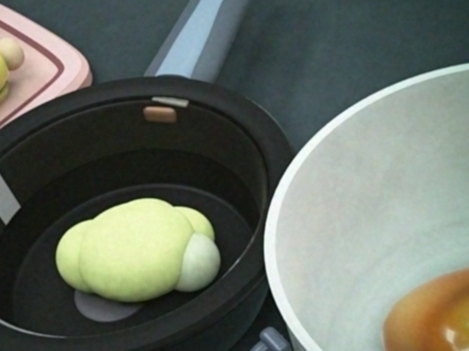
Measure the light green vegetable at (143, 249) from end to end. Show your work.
Real span ≈ 4.8 cm
Opposite edges: (57, 266), (213, 236)
Span in pixels = √((213 - 57)² + (266 - 236)²) = 159 px
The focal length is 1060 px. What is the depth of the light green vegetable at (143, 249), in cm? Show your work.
Depth = focal length · real span / span in pixels = 1060 · 4.8 / 159 = 32.0 cm
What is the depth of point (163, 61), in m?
0.353
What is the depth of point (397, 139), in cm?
28.2
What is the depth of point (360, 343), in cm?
28.8
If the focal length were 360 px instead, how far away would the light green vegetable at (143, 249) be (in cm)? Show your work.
Depth = focal length · real span / span in pixels = 360 · 4.8 / 159 = 10.9 cm
